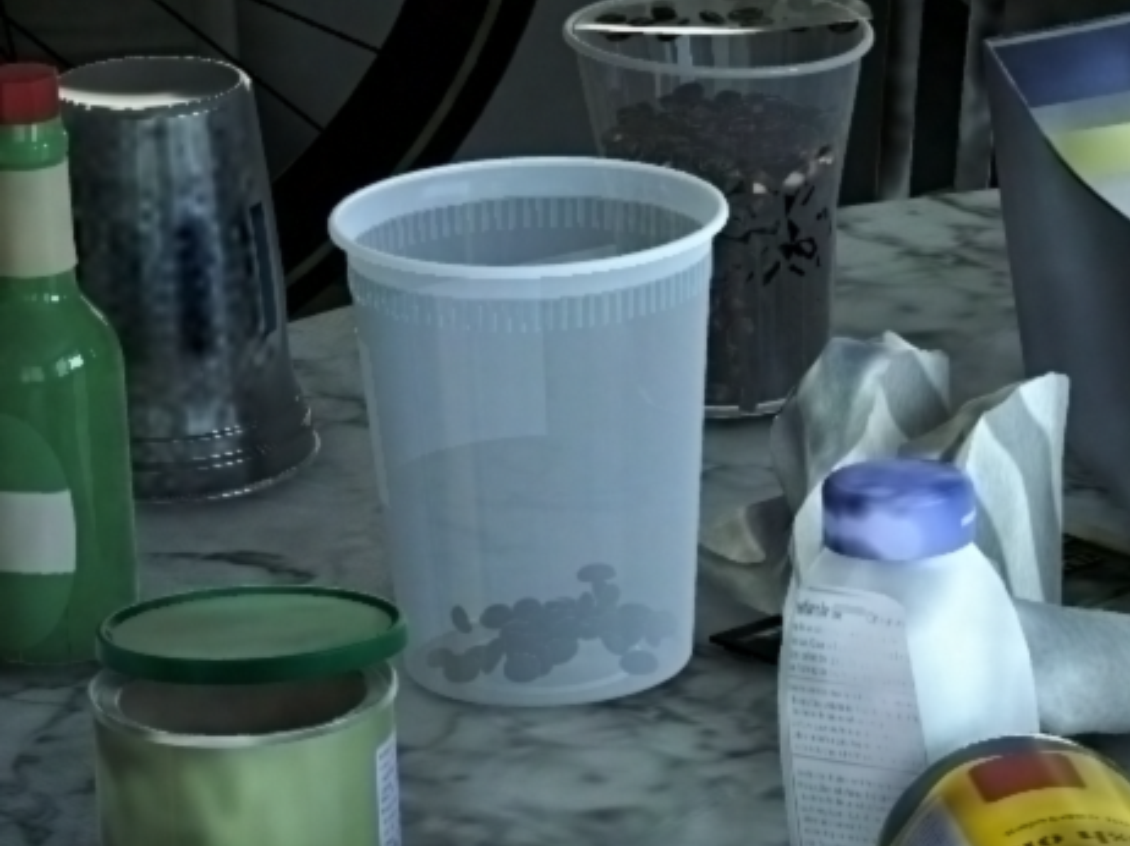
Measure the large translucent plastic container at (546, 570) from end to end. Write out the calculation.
Real size ≈ 16.9 cm
Edge pixels: (528, 157), (528, 706)
Size in pixels = 706 - 157 = 549 px
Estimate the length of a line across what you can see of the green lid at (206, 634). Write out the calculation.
Real size ≈ 8.6 cm
Edge pixels: (96, 634), (408, 634)
Size in pixels = 408 - 96 = 312 px
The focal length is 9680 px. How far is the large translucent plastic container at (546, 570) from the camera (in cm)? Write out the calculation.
Distance = focal length · real size / size in pixels = 9680 · 16.9 / 549 = 298.0 cm
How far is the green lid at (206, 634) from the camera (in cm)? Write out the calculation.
Distance = focal length · real size / size in pixels = 9680 · 8.6 / 312 = 266.8 cm
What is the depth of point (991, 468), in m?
2.756
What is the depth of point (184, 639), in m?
2.661
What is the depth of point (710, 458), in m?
3.021
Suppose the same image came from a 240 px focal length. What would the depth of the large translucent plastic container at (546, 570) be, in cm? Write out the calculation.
Distance = focal length · real size / size in pixels = 240 · 16.9 / 549 = 7.4 cm
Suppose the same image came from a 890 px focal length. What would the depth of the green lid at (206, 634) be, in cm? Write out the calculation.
Distance = focal length · real size / size in pixels = 890 · 8.6 / 312 = 24.5 cm
